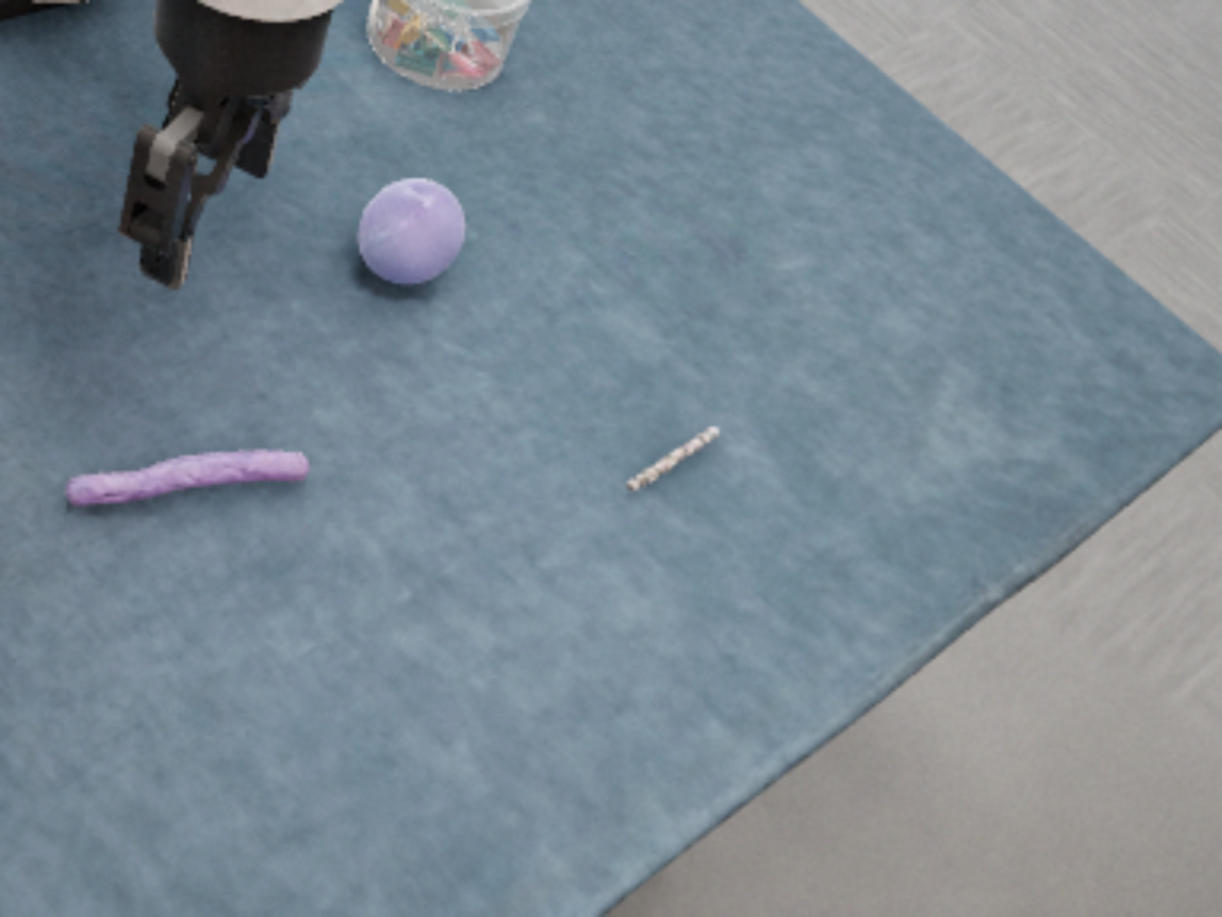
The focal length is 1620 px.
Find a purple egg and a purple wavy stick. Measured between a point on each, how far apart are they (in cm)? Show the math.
Purple egg: at (402, 234), depth ≈ 92.7 cm
Purple wavy stick: at (221, 469), depth ≈ 83.9 cm
Difference in the image plane ≈ 16.2 cm
Depth difference = 92.7 − 83.9 = 8.8 cm
Straight-line distance = √(difference in the image plane² + depth difference²) = √(16.2² + 8.8²) = 18.4 cm
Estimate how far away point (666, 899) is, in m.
1.602
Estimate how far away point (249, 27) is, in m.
0.662
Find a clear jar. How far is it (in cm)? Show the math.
Location: (434, 52)
Edges: (369, 37), (505, 56)
Size in pixels = √((505 − 369)² + (56 − 37)²) = 137 px
Actual size ≈ 9.3 cm
Distance = focal length × actual size / size in pixels = 1620 × 9.3 / 137 = 110.0 cm
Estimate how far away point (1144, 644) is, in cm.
197.2
